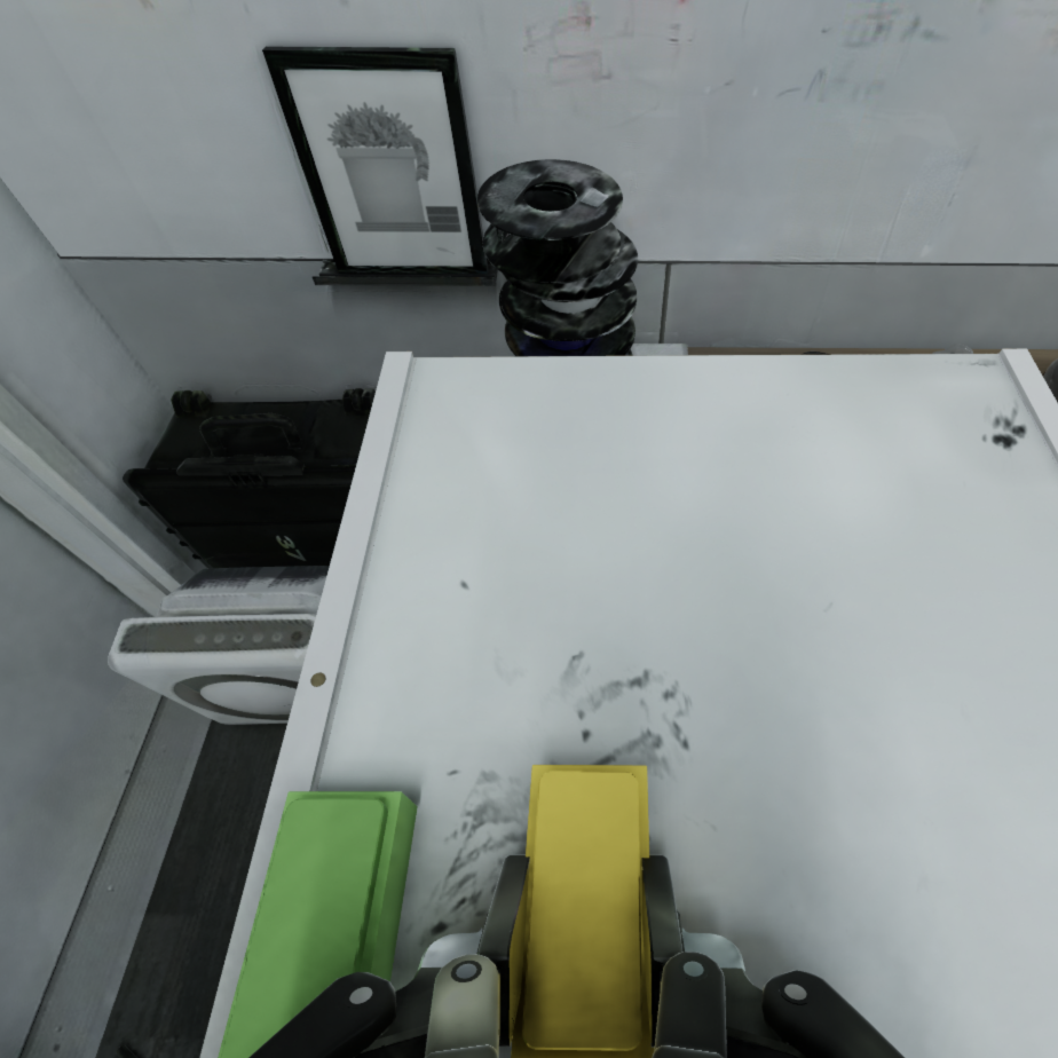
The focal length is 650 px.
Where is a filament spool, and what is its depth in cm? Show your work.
Location: (522, 239)
Opposite edges: (487, 221), (611, 221)
Span in pixels = 611 - 487 = 124 px
True span ≈ 16.2 cm
Depth = focal length * true span / span in pixels = 650 * 16.2 / 124 = 84.9 cm
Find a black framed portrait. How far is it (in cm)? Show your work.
Location: (365, 166)
Opposite edges: (303, 170), (470, 145)
Span in pixels = sqrt((470 - 303)^2 + (170 - 145)^2) = 169 px
True span ≈ 26.7 cm
Depth = focal length * true span / span in pixels = 650 * 26.7 / 169 = 102.7 cm
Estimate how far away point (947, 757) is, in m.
0.207
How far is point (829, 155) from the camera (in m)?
1.014
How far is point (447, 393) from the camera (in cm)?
30.0
